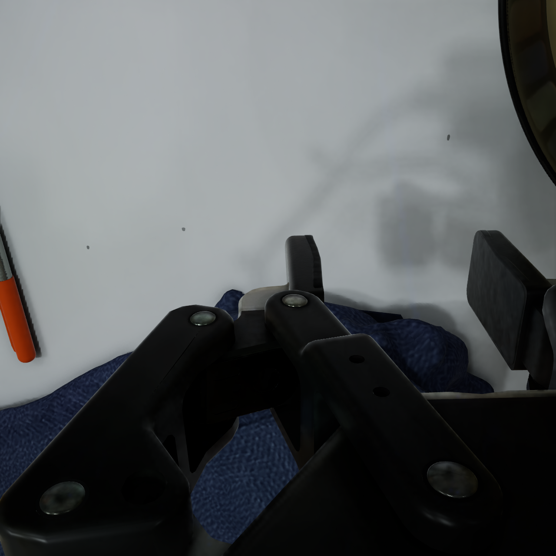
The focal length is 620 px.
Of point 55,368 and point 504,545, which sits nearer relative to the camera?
point 504,545

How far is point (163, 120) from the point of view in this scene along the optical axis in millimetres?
345

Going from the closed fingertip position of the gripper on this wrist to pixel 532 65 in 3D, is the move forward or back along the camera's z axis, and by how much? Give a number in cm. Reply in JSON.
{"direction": "forward", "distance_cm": 2.6}

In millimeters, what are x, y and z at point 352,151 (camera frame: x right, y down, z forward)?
(39, -66, 325)

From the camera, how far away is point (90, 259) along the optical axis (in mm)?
397

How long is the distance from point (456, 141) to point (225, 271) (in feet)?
0.50

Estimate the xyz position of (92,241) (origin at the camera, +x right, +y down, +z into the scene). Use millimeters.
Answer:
(-117, -23, 391)

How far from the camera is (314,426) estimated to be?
104 mm

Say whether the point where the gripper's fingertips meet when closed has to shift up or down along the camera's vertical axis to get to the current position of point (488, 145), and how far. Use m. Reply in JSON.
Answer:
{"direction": "up", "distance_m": 0.061}

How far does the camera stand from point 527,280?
0.452 ft

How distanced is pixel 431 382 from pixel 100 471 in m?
0.25

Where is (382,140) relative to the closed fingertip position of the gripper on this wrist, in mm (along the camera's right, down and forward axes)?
(23, -66, 146)

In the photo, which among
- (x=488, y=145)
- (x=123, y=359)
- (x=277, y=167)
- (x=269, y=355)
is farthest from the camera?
(x=123, y=359)

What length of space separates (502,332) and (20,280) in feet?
1.16

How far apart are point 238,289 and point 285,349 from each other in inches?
10.41

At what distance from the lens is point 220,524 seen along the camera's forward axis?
1.253 ft

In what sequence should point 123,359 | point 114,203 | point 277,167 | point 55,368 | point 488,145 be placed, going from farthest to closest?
point 55,368, point 123,359, point 114,203, point 277,167, point 488,145

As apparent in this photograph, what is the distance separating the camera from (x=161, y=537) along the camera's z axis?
0.250ft

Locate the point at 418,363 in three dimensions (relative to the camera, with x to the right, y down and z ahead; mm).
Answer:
(69, 42, 306)

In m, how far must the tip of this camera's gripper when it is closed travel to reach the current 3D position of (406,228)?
0.17

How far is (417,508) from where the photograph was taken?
7.1 centimetres

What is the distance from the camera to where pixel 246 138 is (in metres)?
0.34

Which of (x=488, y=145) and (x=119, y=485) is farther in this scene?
(x=488, y=145)

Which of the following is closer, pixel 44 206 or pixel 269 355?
pixel 269 355

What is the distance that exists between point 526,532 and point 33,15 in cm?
35.7

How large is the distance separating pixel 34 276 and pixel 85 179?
85 millimetres

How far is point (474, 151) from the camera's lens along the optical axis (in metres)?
0.31
